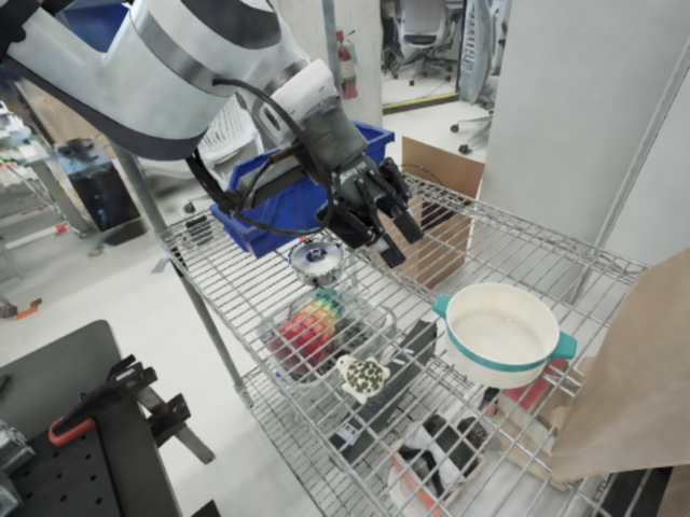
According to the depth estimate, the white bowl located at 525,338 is 46.9 centimetres from the camera.
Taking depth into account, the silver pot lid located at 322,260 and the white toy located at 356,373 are 21.5 centimetres apart.
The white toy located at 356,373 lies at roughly 42.3 centimetres from the camera.
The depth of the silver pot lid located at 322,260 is 58.4 centimetres.
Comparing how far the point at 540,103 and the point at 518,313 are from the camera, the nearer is the point at 518,313.
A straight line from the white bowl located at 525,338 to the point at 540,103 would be 98.4 centimetres long.
